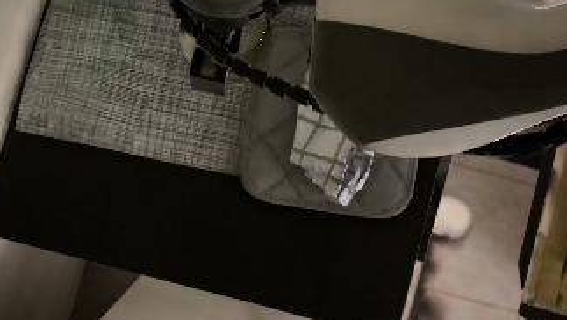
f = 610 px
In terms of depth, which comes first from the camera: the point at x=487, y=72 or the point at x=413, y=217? The point at x=487, y=72.
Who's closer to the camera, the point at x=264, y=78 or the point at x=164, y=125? The point at x=264, y=78.
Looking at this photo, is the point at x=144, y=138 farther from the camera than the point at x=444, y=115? Yes.
